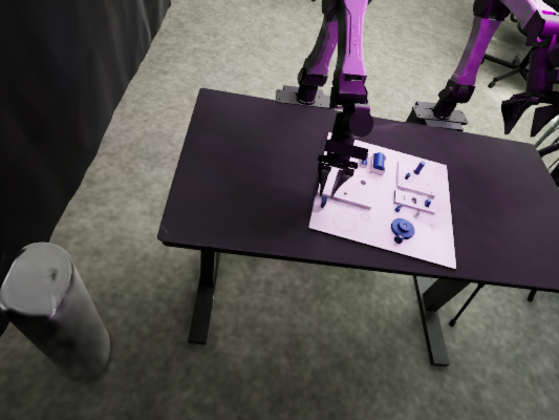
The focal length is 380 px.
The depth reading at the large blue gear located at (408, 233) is 98 cm.
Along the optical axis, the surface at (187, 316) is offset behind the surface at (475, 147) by 26 cm.
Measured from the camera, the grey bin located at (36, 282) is 96 cm away.
